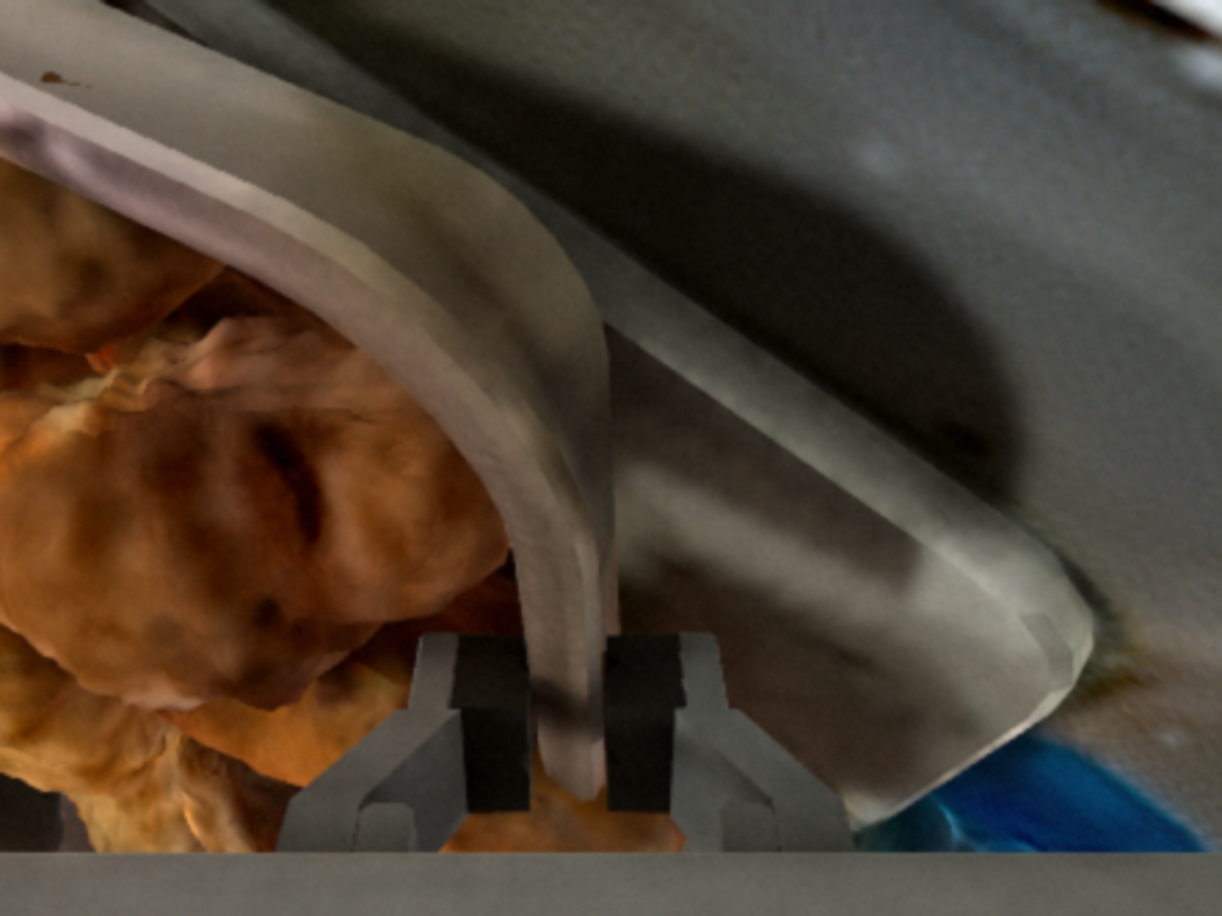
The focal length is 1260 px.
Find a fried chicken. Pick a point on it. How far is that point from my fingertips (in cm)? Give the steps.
Where the fingertips would meet: pixel (569, 666), depth ≈ 17.3 cm
Fried chicken: pixel (260, 506), depth ≈ 15.2 cm
Forward = object depth − fingertip depth = 15.2 − 17.3 = -2.1 cm
Right of the fingertips ≈ -3.7 cm
Down from the fingertips ≈ -2.2 cm
Distance = √(forward² + right² + down²) = √((-2.1)² + (-3.7)² + (-2.2)²) = 4.8 cm
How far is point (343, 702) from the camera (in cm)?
18.4
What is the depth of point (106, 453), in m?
0.159
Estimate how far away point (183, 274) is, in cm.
15.9
